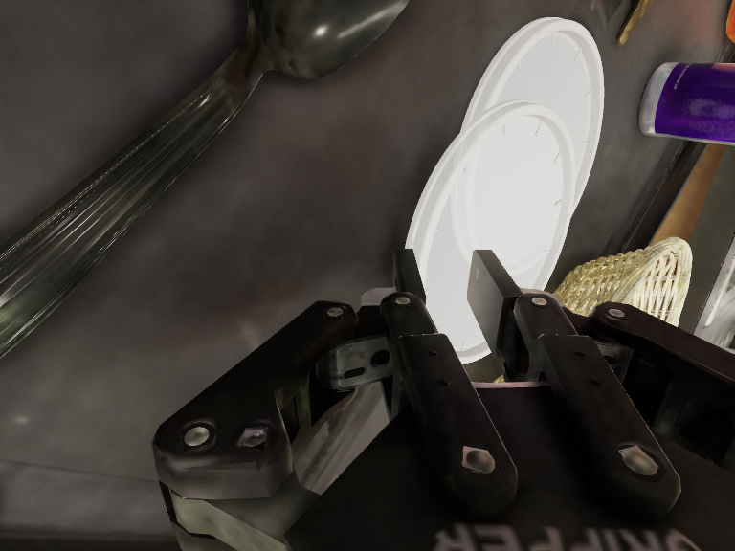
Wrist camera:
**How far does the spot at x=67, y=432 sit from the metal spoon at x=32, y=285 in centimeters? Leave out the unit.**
4.6

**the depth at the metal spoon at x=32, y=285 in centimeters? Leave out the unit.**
8.9

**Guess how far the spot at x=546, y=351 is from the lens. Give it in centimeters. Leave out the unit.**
9.7

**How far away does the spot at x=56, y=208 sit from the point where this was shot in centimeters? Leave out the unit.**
8.7

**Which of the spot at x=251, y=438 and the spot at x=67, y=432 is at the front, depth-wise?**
spot at x=251, y=438

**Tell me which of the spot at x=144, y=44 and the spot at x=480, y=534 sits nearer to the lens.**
spot at x=480, y=534

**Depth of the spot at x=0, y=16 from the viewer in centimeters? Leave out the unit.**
8.1

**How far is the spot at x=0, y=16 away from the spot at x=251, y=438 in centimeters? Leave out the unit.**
8.7

